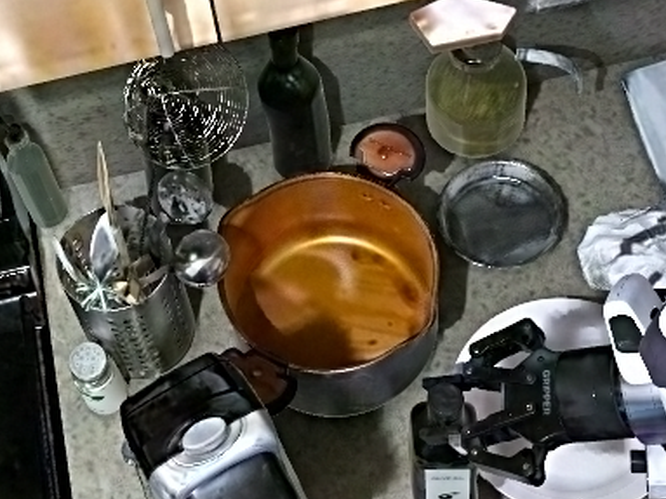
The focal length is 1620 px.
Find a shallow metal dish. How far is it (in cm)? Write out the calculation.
Position in the image: (522, 206)
Edge pixels: (436, 214), (562, 214)
Span in pixels = 562 − 436 = 126 px
Actual span ≈ 13.3 cm
Distance = focal length × actual span ÷ span in pixels = 1620 × 13.3 ÷ 126 = 171.0 cm
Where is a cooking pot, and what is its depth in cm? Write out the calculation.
Position in the image: (366, 279)
Edge pixels: (323, 172), (336, 417)
Span in pixels = √((336 − 323)² + (417 − 172)²) = 245 px
Actual span ≈ 25.3 cm
Distance = focal length × actual span ÷ span in pixels = 1620 × 25.3 ÷ 245 = 167.3 cm
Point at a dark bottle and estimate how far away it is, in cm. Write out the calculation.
Position in the image: (296, 108)
Edge pixels: (262, 108), (324, 95)
Span in pixels = √((324 − 262)² + (108 − 95)²) = 63 px
Actual span ≈ 6.7 cm
Distance = focal length × actual span ÷ span in pixels = 1620 × 6.7 ÷ 63 = 172.3 cm
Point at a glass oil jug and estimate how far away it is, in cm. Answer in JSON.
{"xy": [479, 115], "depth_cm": 173.9}
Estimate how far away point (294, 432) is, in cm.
169.4
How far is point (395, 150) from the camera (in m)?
1.67
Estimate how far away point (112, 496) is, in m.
1.69
